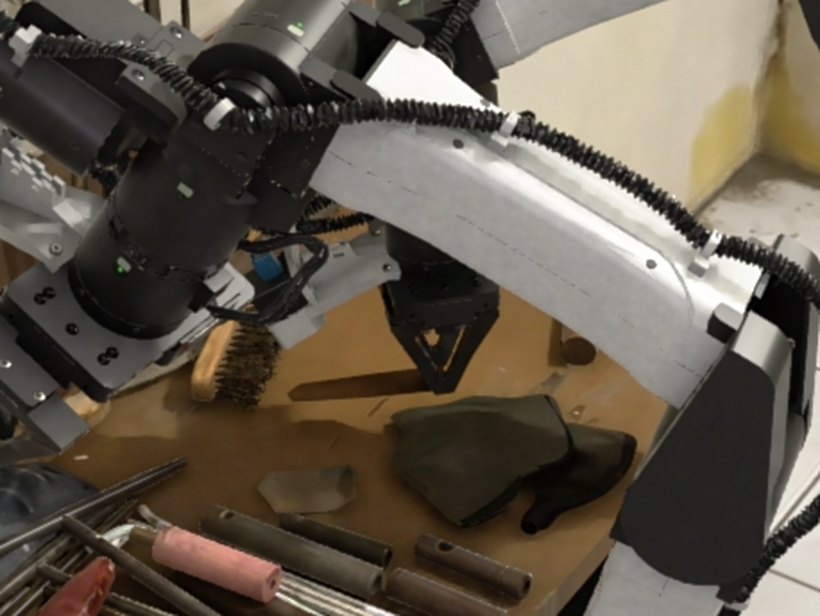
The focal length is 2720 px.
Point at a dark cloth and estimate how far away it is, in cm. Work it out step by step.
Location: (469, 434)
Endpoints: (395, 468), (631, 461)
Span in pixels = sqrt((631 - 395)^2 + (468 - 461)^2) = 236 px
Real span ≈ 15.2 cm
Distance = focal length * real span / span in pixels = 2720 * 15.2 / 236 = 175.2 cm
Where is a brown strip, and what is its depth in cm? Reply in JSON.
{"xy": [308, 391], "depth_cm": 171.3}
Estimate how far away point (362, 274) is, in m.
1.650
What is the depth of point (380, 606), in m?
1.631
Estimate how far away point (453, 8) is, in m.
1.540
